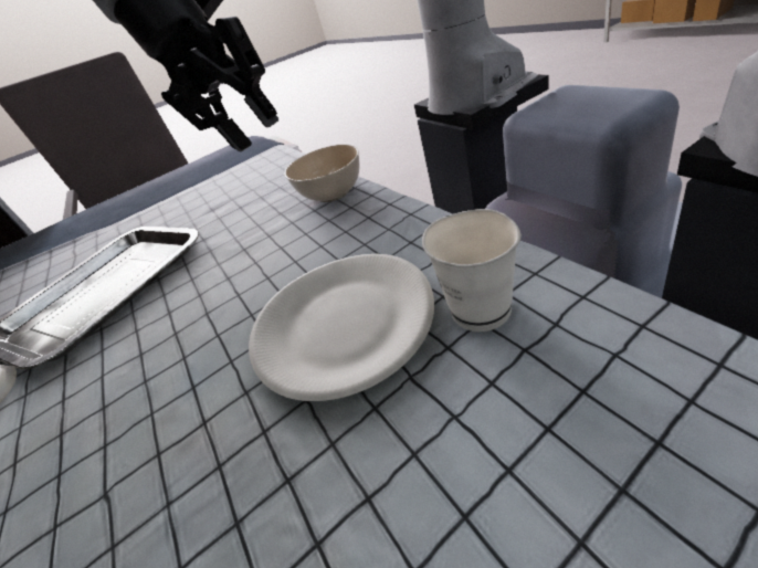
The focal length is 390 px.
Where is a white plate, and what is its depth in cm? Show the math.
Position in the image: (369, 305)
Endpoints: (255, 371), (429, 284)
Apparent size = √((429 − 255)² + (371 − 284)²) = 195 px
Physical size ≈ 17.2 cm
Depth = focal length × physical size / apparent size = 390 × 17.2 / 195 = 34.4 cm
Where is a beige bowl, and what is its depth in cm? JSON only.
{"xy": [327, 169], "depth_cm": 63.8}
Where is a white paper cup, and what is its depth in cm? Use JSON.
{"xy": [477, 293], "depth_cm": 29.4}
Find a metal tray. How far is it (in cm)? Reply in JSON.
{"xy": [87, 295], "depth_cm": 54.1}
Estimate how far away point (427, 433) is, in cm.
26.8
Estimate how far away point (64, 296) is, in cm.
55.5
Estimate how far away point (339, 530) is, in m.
0.234
